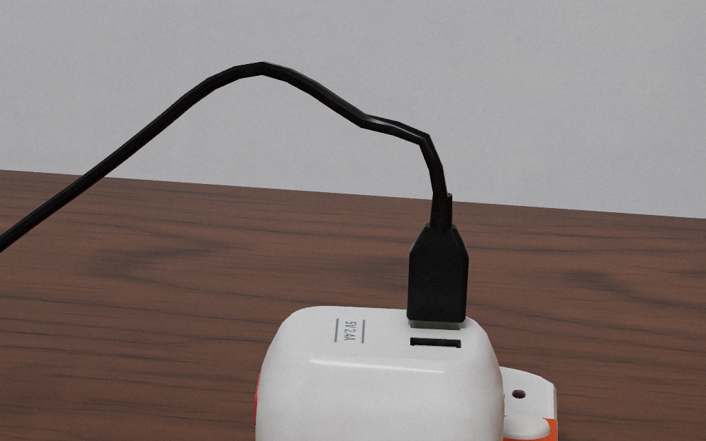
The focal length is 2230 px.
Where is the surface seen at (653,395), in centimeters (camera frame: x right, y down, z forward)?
(9.6, 5.6, 71.3)

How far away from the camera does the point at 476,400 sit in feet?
1.862

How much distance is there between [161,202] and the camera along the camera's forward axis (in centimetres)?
86.4

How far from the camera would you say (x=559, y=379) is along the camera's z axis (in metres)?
0.721

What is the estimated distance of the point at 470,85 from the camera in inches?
34.02

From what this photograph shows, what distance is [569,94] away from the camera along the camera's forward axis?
0.862 metres

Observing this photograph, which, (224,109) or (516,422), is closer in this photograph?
(516,422)

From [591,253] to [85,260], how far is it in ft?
0.614

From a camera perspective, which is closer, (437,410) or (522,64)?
(437,410)

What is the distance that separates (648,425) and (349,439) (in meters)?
0.154

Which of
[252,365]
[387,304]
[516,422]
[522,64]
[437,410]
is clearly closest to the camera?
[437,410]

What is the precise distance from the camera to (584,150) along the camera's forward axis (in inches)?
34.18

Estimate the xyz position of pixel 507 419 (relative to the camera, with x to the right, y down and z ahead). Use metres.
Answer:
(0.043, 0.056, 0.626)

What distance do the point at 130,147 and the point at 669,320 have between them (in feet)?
0.789

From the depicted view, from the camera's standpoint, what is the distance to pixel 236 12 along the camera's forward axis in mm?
864

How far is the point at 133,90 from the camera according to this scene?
0.878m

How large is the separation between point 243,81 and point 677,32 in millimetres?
169
